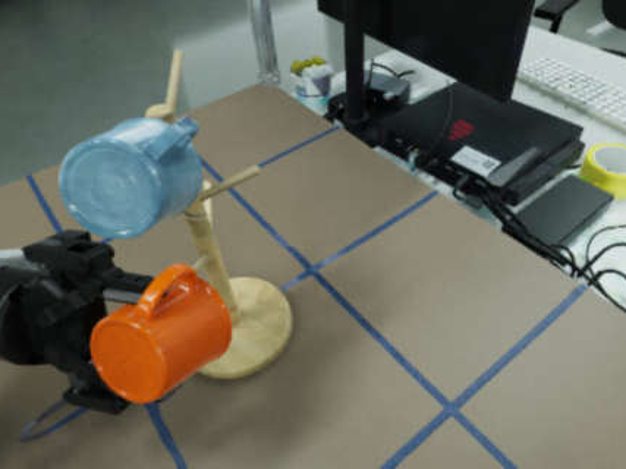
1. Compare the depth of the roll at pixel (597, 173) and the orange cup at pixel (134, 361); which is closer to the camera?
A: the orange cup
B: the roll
A
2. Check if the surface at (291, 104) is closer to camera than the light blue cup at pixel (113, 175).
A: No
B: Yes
A
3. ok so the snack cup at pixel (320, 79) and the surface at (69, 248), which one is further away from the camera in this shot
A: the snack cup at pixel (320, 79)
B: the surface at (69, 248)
A
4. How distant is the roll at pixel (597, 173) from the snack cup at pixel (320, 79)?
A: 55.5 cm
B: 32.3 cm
A
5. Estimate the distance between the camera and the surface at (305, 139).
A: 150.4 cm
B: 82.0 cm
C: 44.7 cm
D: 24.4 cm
B
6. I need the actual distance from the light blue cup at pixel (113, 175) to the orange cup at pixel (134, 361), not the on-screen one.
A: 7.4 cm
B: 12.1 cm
B
